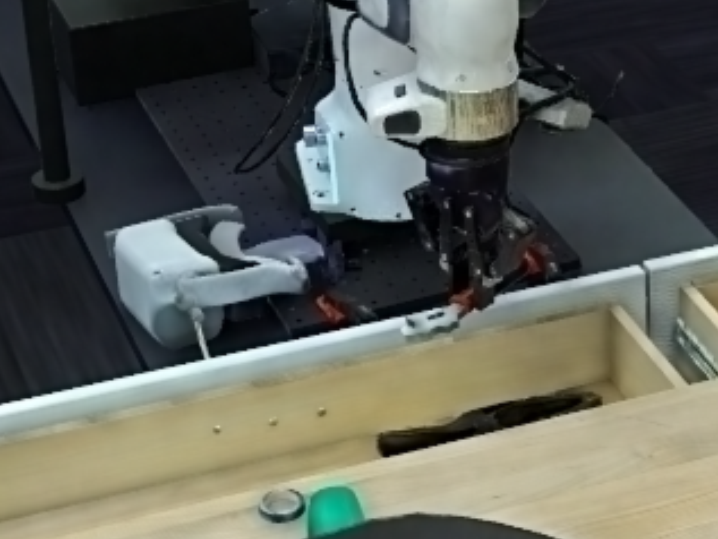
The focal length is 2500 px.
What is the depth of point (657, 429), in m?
2.07
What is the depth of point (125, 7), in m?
2.88
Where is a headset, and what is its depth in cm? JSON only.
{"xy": [198, 281], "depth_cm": 236.4}
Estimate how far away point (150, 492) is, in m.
2.25
